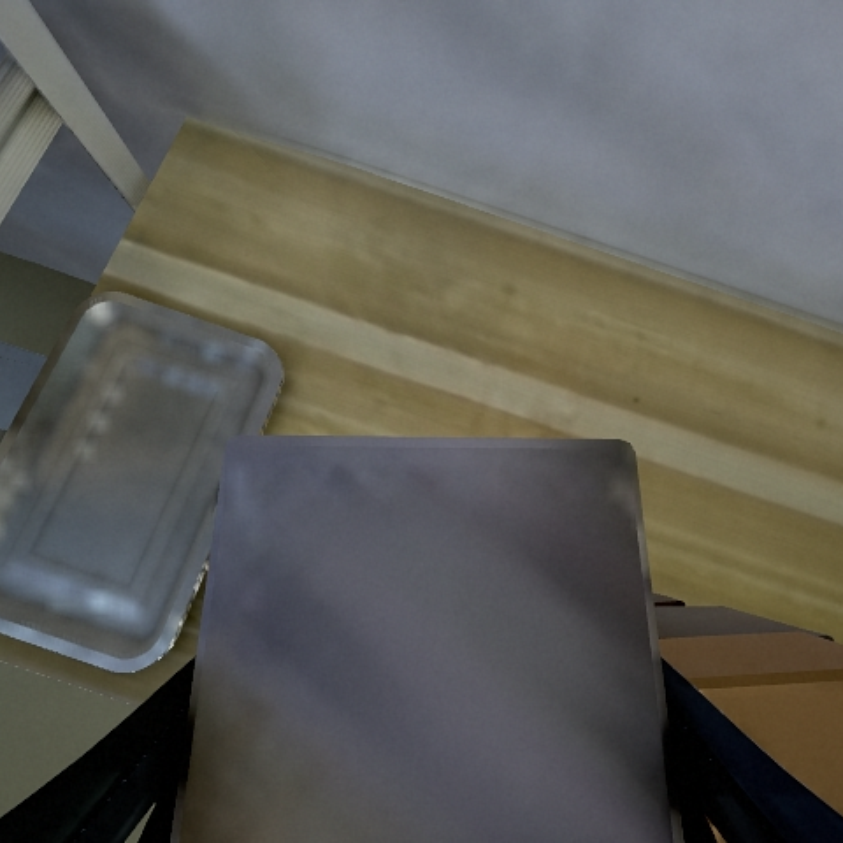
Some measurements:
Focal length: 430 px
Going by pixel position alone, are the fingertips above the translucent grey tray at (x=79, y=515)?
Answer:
no
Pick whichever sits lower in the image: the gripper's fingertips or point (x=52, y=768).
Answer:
point (x=52, y=768)
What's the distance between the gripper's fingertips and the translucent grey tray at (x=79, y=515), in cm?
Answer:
roughly 42.4 centimeters
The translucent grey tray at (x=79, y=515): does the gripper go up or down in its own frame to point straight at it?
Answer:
down
